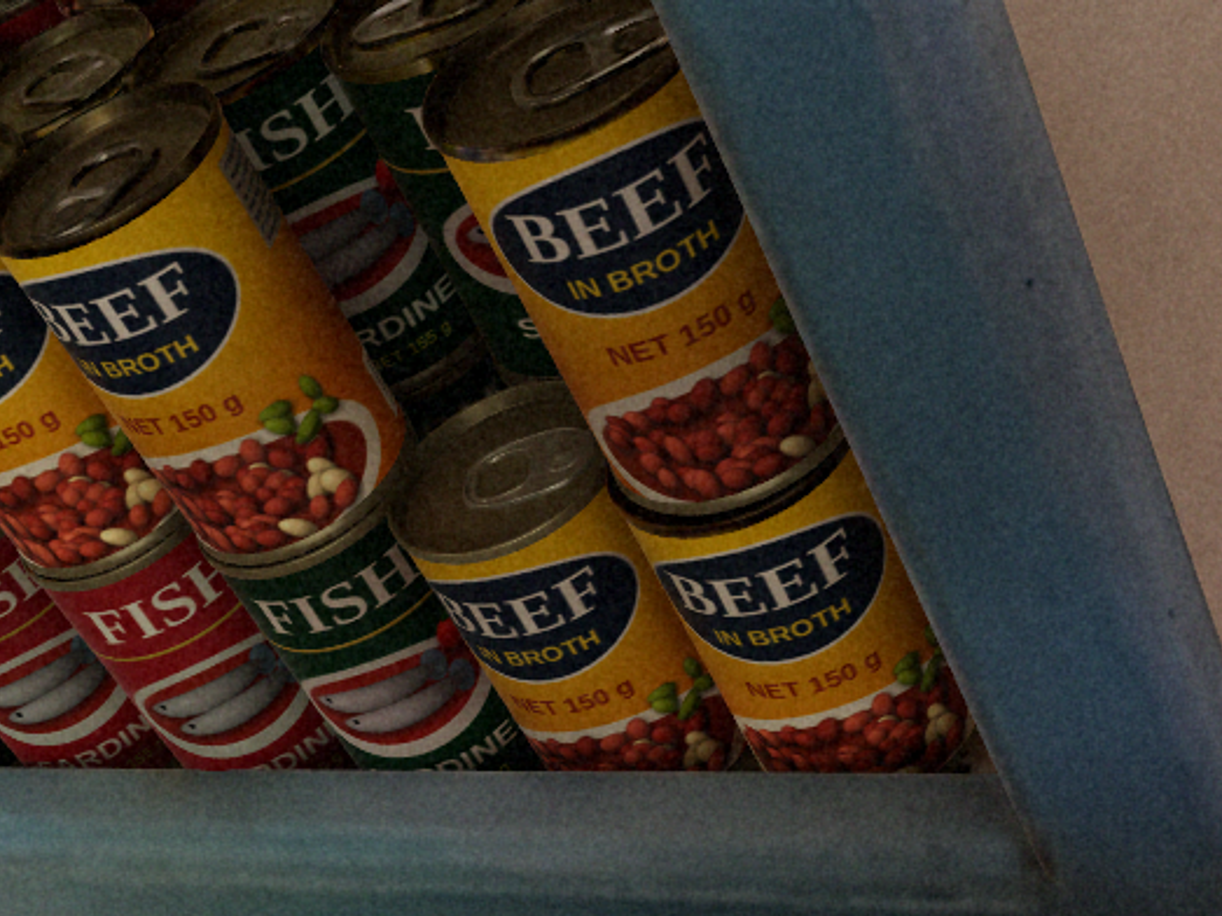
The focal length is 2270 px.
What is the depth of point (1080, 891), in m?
0.418
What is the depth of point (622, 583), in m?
0.464
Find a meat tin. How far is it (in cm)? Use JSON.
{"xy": [255, 440], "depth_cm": 45.7}
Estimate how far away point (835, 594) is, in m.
0.440
